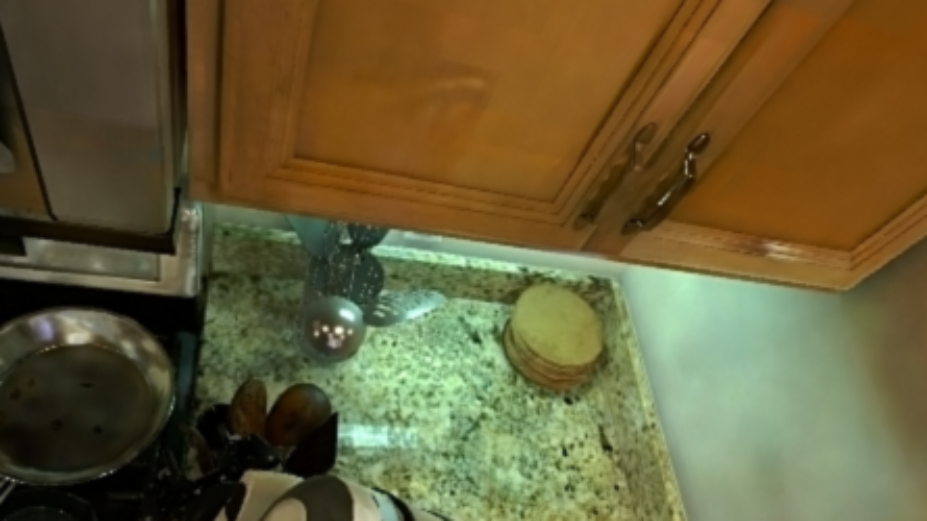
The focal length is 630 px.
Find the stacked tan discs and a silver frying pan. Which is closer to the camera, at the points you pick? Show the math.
Stacked tan discs: at (540, 307), depth ~ 116.1 cm
Silver frying pan: at (90, 424), depth ~ 88.3 cm
Compare the depths: 88.3 < 116.1
Answer: silver frying pan
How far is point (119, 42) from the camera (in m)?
0.332
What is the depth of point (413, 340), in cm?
114.8
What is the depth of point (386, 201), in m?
0.551
